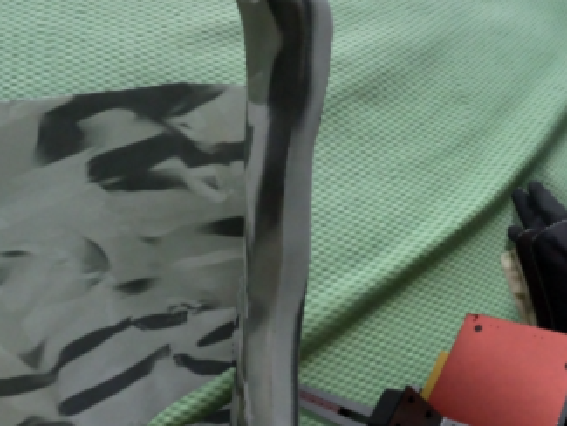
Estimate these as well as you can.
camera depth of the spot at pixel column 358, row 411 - 29.6 cm
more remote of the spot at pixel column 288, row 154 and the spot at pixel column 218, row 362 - the spot at pixel column 218, row 362
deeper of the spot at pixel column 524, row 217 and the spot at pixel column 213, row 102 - the spot at pixel column 524, row 217
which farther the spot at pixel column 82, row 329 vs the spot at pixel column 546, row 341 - the spot at pixel column 82, row 329
